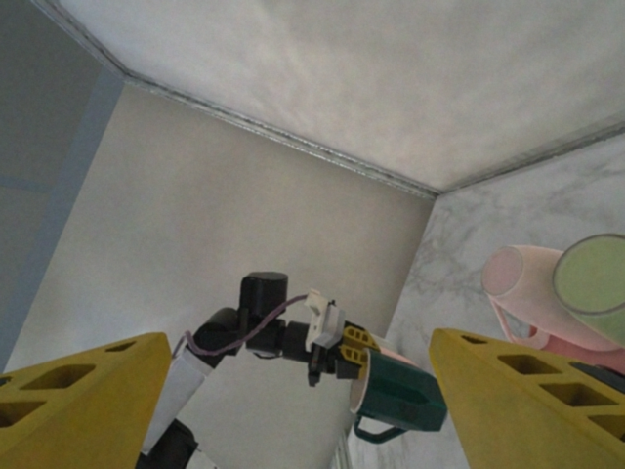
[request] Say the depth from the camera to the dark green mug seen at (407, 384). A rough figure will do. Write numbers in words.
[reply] Thirty-three centimetres
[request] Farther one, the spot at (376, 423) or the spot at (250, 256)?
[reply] The spot at (250, 256)
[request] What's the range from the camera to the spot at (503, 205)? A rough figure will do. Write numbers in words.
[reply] Forty-five centimetres
